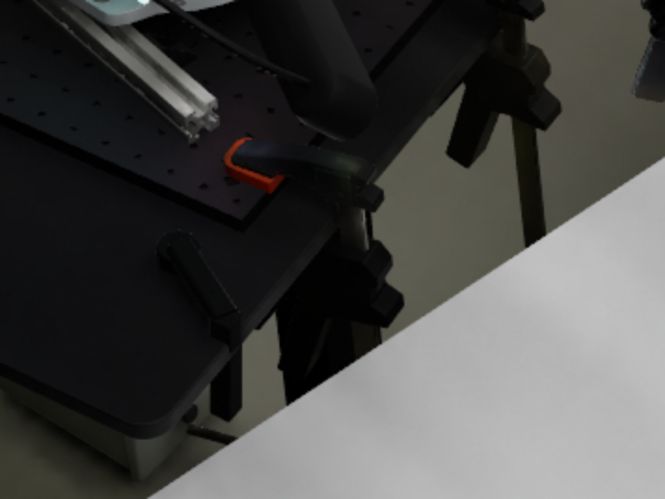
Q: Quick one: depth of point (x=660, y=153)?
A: 3.27m
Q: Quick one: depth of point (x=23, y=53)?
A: 2.24m
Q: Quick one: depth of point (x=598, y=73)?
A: 3.34m
